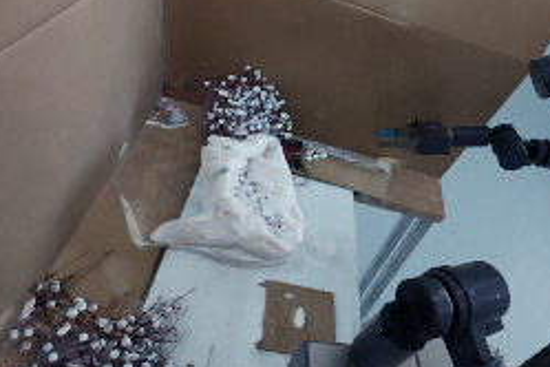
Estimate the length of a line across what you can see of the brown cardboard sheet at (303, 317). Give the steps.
Real size ~ 14.6 cm
Edges: (263, 316), (335, 319)
Apparent size = sqrt((335 - 263)**2 + (319 - 316)**2) = 72 px
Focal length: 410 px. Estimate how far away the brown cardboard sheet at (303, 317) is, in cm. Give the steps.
Distance = focal length * real size / apparent size = 410 * 14.6 / 72 = 83.1 cm
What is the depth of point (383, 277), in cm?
142.2
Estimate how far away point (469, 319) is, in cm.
41.3
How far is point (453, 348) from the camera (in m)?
0.433
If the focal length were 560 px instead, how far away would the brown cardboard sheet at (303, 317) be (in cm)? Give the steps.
Distance = focal length * real size / apparent size = 560 * 14.6 / 72 = 113.6 cm
